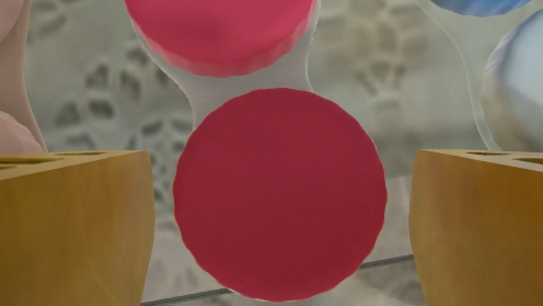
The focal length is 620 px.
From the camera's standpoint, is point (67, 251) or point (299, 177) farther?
point (299, 177)

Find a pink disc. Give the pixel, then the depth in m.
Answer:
(307, 192), 0.079 m

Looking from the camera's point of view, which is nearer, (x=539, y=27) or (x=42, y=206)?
(x=42, y=206)

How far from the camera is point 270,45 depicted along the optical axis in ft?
0.269

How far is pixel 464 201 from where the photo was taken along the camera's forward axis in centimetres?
6.9

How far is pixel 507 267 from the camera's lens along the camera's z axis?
59 mm

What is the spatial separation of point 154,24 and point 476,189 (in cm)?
4.5

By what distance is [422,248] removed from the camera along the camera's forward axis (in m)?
0.087

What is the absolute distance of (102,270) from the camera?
68 mm

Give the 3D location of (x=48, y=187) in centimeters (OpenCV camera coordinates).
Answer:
(-1.9, 0.3, 5.3)

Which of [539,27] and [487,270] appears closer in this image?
[487,270]

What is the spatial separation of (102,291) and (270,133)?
0.028 metres

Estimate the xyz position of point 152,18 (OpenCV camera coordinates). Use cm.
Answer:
(-1.6, -1.8, 8.1)

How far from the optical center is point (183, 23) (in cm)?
8.1

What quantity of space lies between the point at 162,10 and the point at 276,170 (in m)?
0.026

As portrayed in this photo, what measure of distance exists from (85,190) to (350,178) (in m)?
0.033

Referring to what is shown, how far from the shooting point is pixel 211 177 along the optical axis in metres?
0.079

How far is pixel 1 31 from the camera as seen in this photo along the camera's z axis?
91mm
